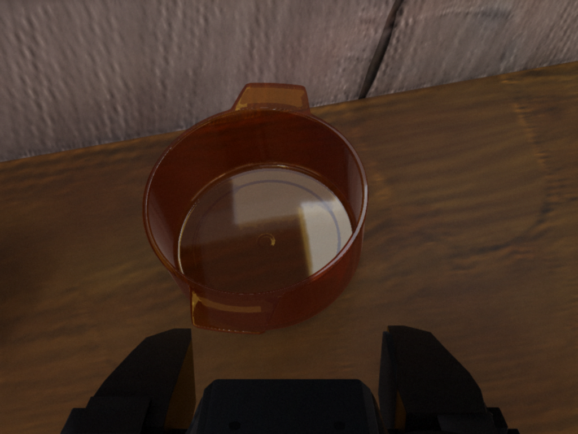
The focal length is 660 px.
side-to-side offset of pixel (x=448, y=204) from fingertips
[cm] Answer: right 6.9cm
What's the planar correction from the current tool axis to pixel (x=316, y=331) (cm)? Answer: right 1.1cm, down 3.5cm
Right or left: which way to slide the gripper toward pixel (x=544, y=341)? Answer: right
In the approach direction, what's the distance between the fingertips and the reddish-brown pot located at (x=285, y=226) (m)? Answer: 0.103m
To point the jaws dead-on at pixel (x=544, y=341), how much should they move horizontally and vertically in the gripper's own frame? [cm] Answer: right 9.7cm, down 3.3cm
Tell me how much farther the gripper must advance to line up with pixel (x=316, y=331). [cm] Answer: 6.7cm
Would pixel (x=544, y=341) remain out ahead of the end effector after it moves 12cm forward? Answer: no
